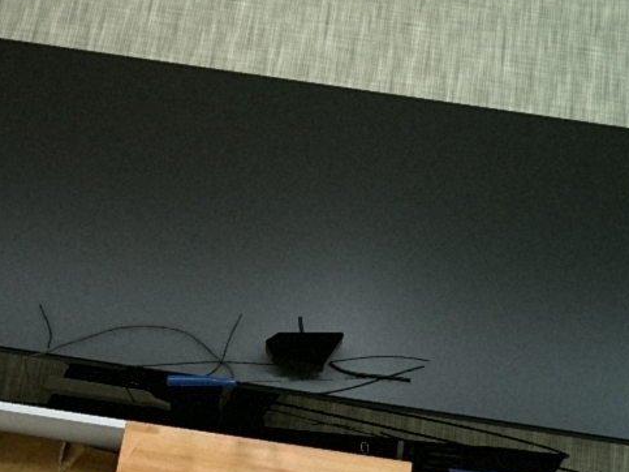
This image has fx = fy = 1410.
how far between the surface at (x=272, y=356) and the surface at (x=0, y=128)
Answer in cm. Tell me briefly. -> approx 78 cm
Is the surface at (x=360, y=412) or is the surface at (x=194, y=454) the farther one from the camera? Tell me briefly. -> The surface at (x=360, y=412) is further away.
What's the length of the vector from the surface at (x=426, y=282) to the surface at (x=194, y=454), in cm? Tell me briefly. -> It comes to 59 cm.
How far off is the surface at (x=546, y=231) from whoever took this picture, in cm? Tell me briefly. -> About 294 cm from the camera.
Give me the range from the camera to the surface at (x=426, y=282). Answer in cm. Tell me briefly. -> The surface at (x=426, y=282) sits about 287 cm away.
